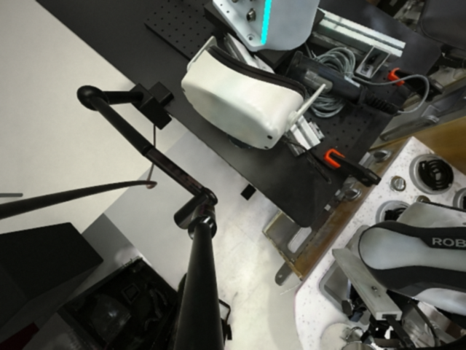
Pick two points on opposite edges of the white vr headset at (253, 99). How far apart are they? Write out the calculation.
True span: about 16.7 cm
Endpoints: (187, 71), (298, 119)
Span in pixels = sqrt((298 - 187)^2 + (119 - 71)^2) = 121 px
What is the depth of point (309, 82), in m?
0.290
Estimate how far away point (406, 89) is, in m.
0.351
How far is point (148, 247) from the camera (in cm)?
96.1
